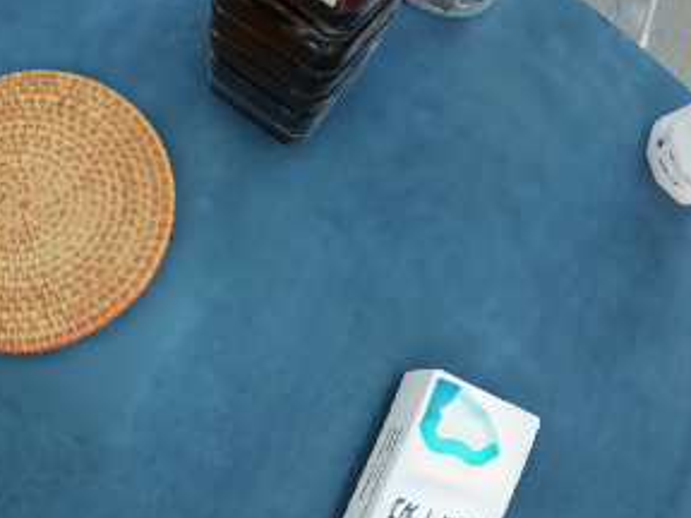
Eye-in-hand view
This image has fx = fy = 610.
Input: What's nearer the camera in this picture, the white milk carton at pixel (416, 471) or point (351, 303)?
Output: The white milk carton at pixel (416, 471)
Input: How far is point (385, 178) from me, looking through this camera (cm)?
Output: Around 33.6 cm
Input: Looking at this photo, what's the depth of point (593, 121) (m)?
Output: Around 0.389 m
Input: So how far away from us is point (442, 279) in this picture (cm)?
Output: Around 33.2 cm
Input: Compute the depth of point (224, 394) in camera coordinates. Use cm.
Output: Around 28.9 cm
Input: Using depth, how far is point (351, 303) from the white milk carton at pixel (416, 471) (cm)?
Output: Around 9.4 cm
